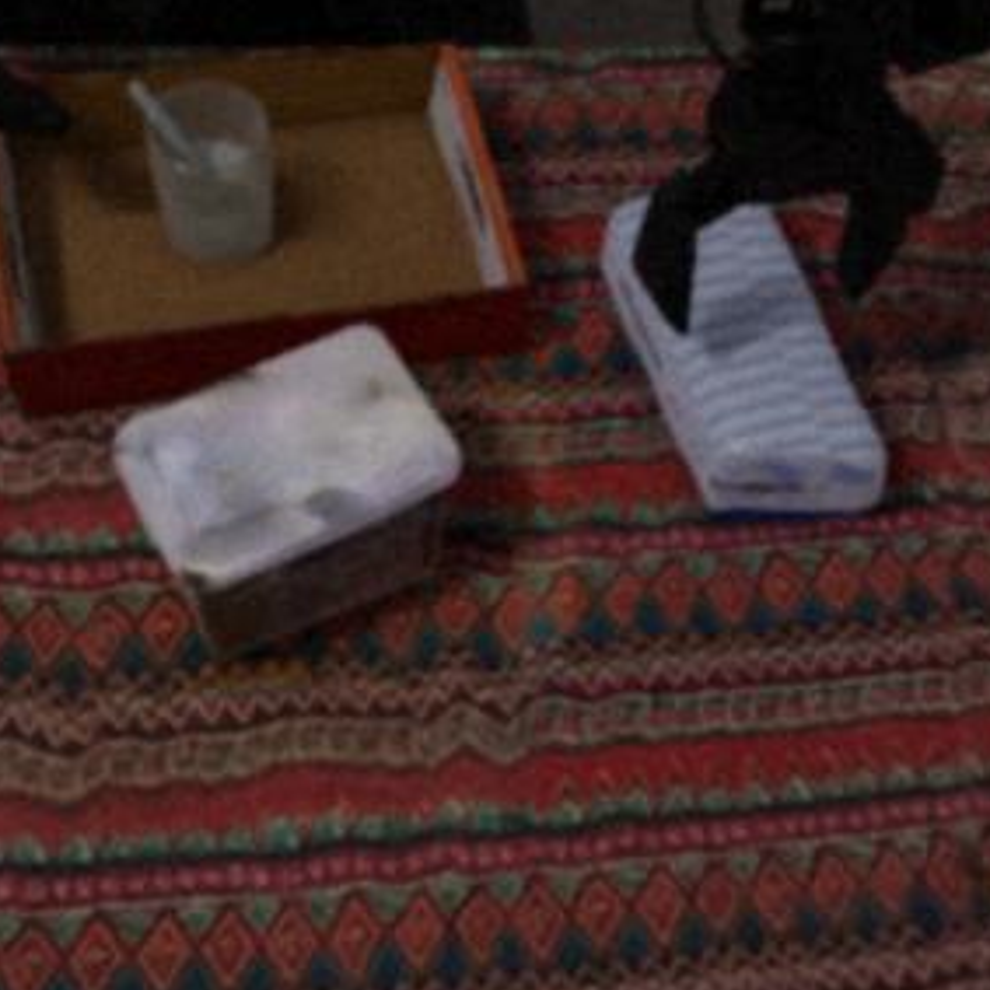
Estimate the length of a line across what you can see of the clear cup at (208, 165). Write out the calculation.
True span ≈ 11.7 cm
Edges: (202, 80), (217, 265)
Apparent span = √((217 - 202)² + (265 - 80)²) = 186 px
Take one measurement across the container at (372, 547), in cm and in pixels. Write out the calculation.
True span ≈ 14.8 cm
Edges: (196, 620), (440, 536)
Apparent span = √((440 - 196)² + (620 - 536)²) = 258 px
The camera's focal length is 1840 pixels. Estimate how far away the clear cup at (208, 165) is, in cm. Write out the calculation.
Depth = focal length · true span / apparent span = 1840 · 11.7 / 186 = 115.7 cm
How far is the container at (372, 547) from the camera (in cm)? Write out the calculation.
Depth = focal length · true span / apparent span = 1840 · 14.8 / 258 = 105.6 cm
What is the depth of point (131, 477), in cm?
100.2
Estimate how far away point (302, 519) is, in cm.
100.3
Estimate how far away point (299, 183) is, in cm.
126.4
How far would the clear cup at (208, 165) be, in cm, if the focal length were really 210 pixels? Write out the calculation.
Depth = focal length · true span / apparent span = 210 · 11.7 / 186 = 13.2 cm
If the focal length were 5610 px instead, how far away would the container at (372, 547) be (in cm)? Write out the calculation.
Depth = focal length · true span / apparent span = 5610 · 14.8 / 258 = 321.8 cm
